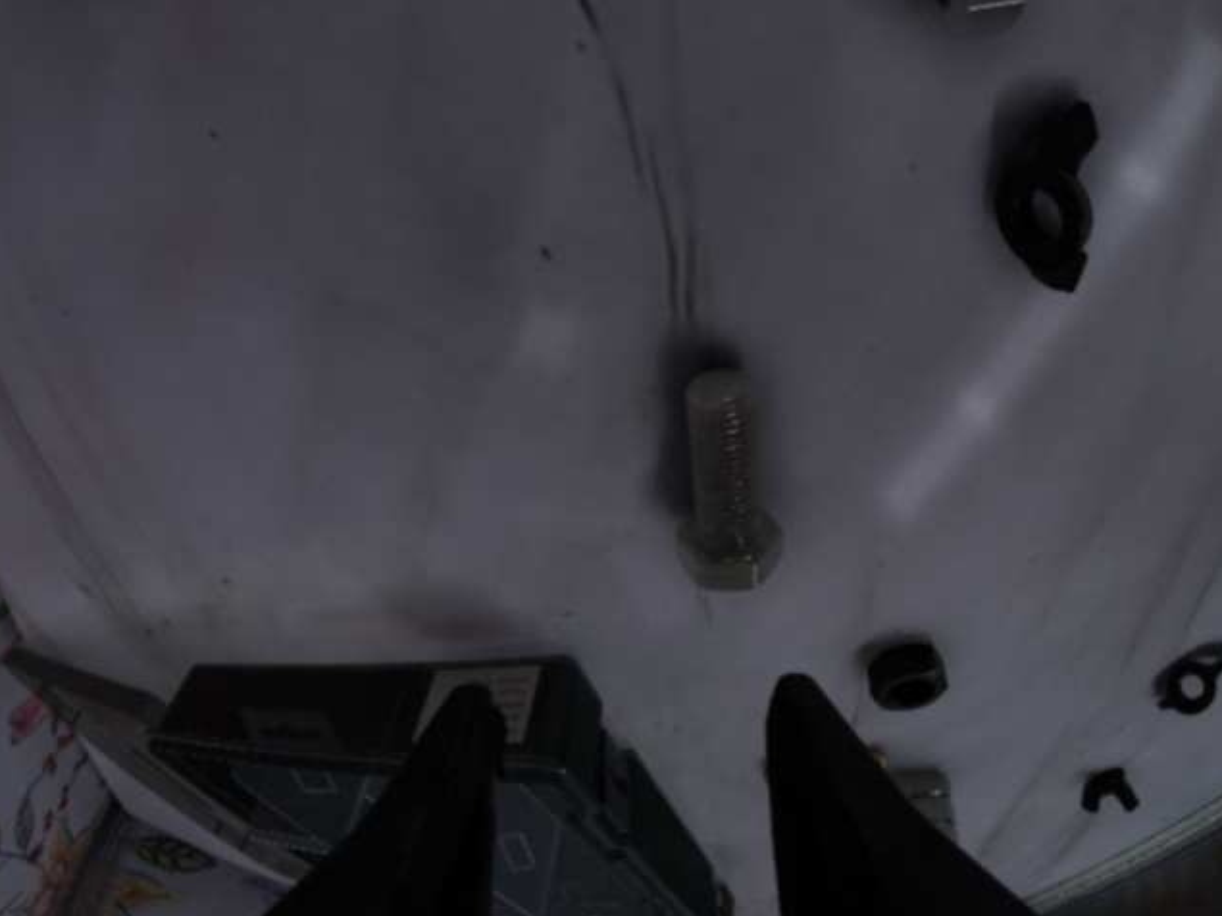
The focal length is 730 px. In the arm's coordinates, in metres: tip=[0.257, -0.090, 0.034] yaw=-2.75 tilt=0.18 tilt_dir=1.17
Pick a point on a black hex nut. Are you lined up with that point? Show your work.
Black hex nut: pixel (901, 666)
Going straight down, the gripper lands at: (668, 390)
Gap right in the image ≈ 0.076 m
Gap up in the image ≈ -0.093 m
Image right, in the arm's axes = (cos(yaw), sin(yaw)) = (cos(-2.75), sin(-2.75)) = (-0.924, -0.382)
Image up, in the arm's axes = (-sin(yaw), cos(yaw)) = (0.382, -0.924)
Move = gap right × image right + gap up × image up = 0.076 × (-0.924, -0.382) + (-0.093) × (0.382, -0.924) = (-0.106, 0.057) m
Target = tip + move = (0.257, -0.090) + (-0.106, 0.057) = (0.151, -0.033) m
Distance to move = √((-0.106)² + 0.057²) = 0.120 m
Lined up (within 0.02 m)? 0.120 ≥ 0.02, so no
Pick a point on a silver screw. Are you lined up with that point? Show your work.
Silver screw: pixel (743, 545)
Going straight down, the gripper lands at: (668, 390)
Gap right in the image ≈ 0.020 m
Gap up in the image ≈ -0.031 m
Image right, in the arm's axes = (cos(yaw), sin(yaw)) = (cos(-2.75), sin(-2.75)) = (-0.924, -0.382)
Image up, in the arm's axes = (-sin(yaw), cos(yaw)) = (0.382, -0.924)
Move = gap right × image right + gap up × image up = 0.020 × (-0.924, -0.382) + (-0.031) × (0.382, -0.924) = (-0.030, 0.021) m
Target = tip + move = (0.257, -0.090) + (-0.030, 0.021) = (0.227, -0.069) m
Distance to move = √((-0.030)² + 0.021²) = 0.037 m
Lined up (within 0.02 m)? 0.037 ≥ 0.02, so no
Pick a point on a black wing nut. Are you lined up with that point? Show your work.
Black wing nut: pixel (1070, 195)
Going straight down, the gripper lands at: (668, 390)
Gap right in the image ≈ 0.072 m
Gap up in the image ≈ 0.060 m
Image right, in the arm's axes = (cos(yaw), sin(yaw)) = (cos(-2.75), sin(-2.75)) = (-0.924, -0.382)
Image up, in the arm's axes = (-sin(yaw), cos(yaw)) = (0.382, -0.924)
Move = gap right × image right + gap up × image up = 0.072 × (-0.924, -0.382) + 0.060 × (0.382, -0.924) = (-0.044, -0.083) m
Target = tip + move = (0.257, -0.090) + (-0.044, -0.083) = (0.213, -0.173) m
Distance to move = √((-0.044)² + (-0.083)²) = 0.094 m
Lined up (within 0.02 m)? 0.094 ≥ 0.02, so no
